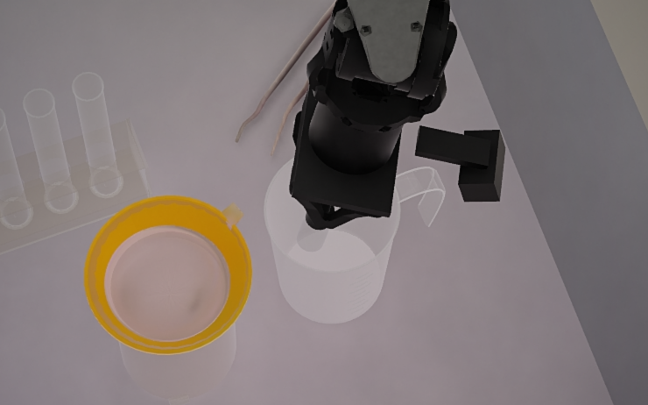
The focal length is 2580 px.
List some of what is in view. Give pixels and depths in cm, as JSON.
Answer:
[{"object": "yellow funnel", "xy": [176, 282], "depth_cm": 175.8}, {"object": "clear test tube", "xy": [54, 151], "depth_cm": 180.0}]

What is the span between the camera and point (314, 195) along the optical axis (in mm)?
1663

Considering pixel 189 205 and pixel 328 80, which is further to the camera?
pixel 189 205

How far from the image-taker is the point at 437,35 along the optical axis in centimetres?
155.9

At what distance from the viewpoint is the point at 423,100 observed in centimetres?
162.8

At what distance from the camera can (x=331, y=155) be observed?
1.67 meters

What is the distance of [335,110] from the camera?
5.326 ft

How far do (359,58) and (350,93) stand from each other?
6.8 centimetres

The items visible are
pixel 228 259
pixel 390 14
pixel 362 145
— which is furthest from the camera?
pixel 228 259

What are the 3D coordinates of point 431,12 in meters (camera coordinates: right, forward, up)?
(0.065, 1.572, 0.116)

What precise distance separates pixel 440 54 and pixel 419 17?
0.04 metres

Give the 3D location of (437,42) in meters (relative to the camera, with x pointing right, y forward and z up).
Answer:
(0.069, 1.559, 0.097)

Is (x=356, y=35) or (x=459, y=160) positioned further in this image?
(x=459, y=160)

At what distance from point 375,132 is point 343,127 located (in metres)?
0.02

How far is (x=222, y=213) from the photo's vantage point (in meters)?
1.75

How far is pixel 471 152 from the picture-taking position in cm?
168.5

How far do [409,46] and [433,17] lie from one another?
0.04 m

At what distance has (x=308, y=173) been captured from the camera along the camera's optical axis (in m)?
1.67
